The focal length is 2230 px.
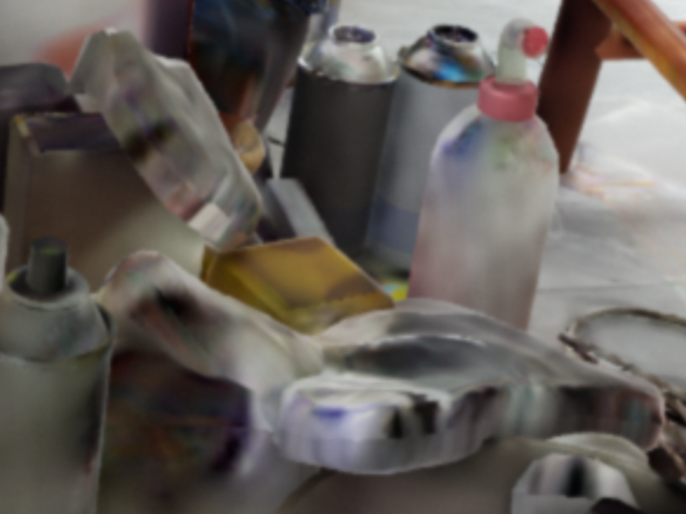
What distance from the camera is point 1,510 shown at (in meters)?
0.85

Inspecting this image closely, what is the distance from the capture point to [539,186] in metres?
1.21

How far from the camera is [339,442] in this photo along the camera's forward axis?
90.1 centimetres

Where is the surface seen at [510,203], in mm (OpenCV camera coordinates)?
(90, -29, 1202)

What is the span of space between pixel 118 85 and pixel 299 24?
314mm

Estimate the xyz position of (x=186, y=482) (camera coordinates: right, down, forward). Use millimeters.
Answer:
(-65, 94, 924)

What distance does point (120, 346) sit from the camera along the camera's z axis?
3.090ft

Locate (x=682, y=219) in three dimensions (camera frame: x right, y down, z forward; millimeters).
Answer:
(223, -25, 1478)

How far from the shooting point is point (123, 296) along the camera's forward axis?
0.94m

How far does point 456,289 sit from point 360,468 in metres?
0.34

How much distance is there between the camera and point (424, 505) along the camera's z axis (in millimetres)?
968

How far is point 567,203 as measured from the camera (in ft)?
4.84

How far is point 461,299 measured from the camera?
1.23m

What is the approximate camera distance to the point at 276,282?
1.06 meters

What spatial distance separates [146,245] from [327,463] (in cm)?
17.1
